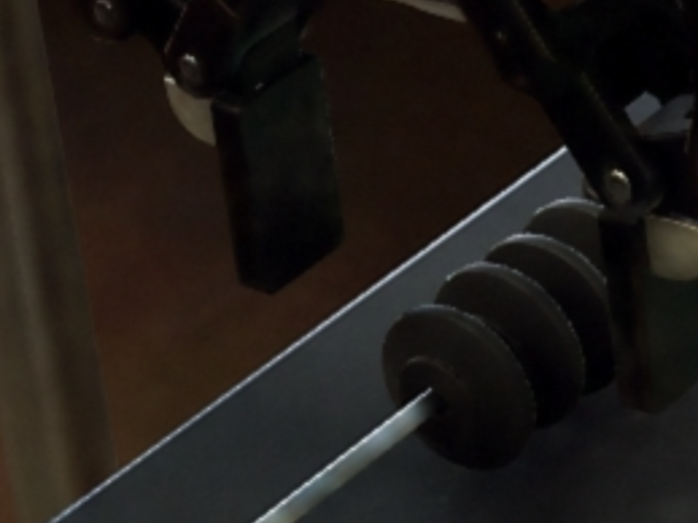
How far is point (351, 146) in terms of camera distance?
265.8 centimetres

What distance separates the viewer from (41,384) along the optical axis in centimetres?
186.7

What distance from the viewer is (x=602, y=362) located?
747 millimetres

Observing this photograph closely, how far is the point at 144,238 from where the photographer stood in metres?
2.59

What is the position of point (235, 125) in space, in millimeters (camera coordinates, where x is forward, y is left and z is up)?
(715, 19, 23)

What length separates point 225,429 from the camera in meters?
0.77

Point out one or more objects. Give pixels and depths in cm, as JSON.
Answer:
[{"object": "black ribbed discs", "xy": [456, 349], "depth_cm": 72.7}]

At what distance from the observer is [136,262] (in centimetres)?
256.5

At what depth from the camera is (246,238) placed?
72.7 centimetres

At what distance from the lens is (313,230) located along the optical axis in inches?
28.98

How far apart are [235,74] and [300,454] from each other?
0.268ft

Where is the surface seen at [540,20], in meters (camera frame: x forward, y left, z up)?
(0.651, -0.029, 0.036)
